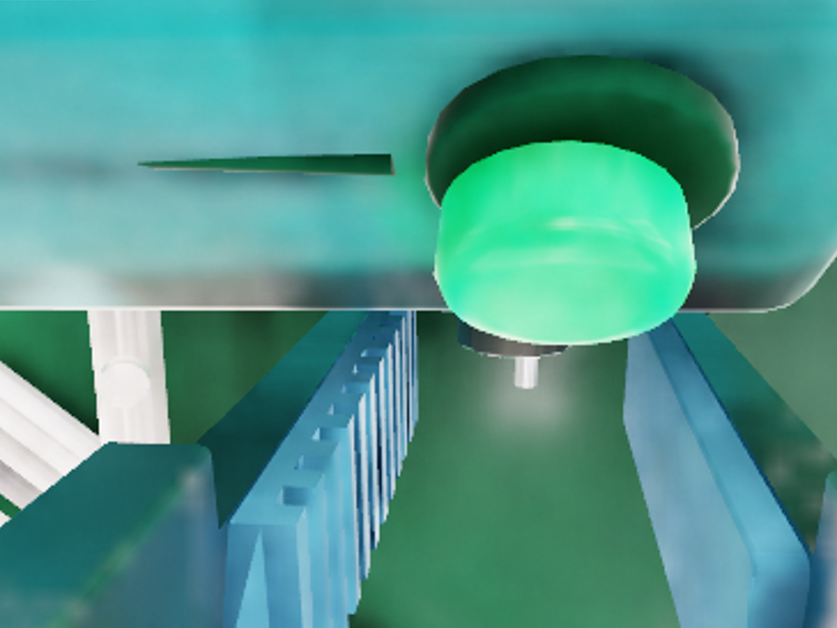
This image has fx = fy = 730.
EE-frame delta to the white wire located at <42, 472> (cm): left by 7.2, down by 2.5, forward by 1.3
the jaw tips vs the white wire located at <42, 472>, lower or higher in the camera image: higher
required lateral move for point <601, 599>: right
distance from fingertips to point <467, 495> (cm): 3.3
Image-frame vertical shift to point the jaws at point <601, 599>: down
